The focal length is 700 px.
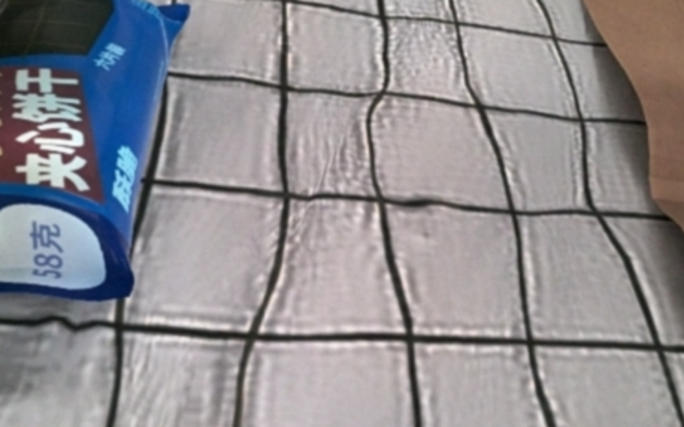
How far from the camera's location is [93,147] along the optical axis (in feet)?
0.530

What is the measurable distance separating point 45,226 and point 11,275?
0.012 meters

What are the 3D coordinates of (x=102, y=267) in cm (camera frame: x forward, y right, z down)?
(15.5, -5.3, 1.2)

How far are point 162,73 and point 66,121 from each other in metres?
0.047

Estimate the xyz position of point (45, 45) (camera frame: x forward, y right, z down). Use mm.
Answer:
(180, -75, -42)

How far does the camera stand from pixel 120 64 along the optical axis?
183mm

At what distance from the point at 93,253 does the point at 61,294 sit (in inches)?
0.46

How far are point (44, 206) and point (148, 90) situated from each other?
0.052m

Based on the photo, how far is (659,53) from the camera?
0.285 metres

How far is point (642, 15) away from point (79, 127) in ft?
0.819

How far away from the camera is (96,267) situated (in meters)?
0.154

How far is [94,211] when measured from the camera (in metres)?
0.153

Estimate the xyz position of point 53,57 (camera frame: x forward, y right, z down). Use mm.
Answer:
(177, -72, -39)

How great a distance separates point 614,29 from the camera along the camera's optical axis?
0.966 feet

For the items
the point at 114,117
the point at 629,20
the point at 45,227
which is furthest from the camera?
the point at 629,20

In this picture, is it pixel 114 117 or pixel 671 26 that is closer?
pixel 114 117

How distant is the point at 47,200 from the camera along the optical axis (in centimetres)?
14.9

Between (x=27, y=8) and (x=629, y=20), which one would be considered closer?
(x=27, y=8)

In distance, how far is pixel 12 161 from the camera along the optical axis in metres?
0.152

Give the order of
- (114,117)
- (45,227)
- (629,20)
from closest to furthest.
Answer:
(45,227), (114,117), (629,20)

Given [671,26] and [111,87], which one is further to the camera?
[671,26]

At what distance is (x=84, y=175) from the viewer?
0.155 m
